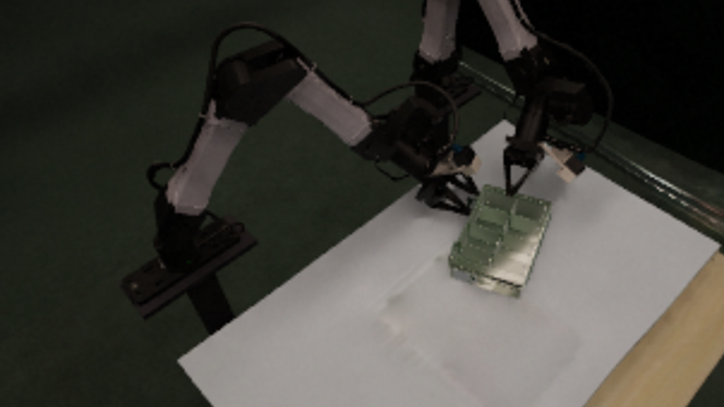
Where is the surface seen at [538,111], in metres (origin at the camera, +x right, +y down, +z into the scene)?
(0.323, -0.169, 1.068)

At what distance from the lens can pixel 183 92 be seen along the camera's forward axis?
8.454 ft

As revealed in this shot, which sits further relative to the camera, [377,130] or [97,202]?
[97,202]

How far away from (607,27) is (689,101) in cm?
35.0

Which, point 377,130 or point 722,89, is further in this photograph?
point 722,89

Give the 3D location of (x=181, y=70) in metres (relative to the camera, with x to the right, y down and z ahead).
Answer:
(-0.776, -0.585, 2.686)

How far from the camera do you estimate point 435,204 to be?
112.5 centimetres

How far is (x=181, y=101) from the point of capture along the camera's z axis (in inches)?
99.74

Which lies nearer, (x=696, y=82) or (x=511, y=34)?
(x=511, y=34)

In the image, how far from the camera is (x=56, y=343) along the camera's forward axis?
182.4 cm

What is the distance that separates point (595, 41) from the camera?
1920mm

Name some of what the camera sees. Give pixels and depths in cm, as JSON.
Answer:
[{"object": "plastic organizer box", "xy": [502, 240], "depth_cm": 104.3}]

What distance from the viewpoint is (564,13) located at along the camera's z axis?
196.9 cm

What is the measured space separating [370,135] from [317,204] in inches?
41.66

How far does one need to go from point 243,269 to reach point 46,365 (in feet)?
1.839

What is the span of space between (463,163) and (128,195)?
151.3 centimetres

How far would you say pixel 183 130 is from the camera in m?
2.406

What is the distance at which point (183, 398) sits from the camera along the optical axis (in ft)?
5.463
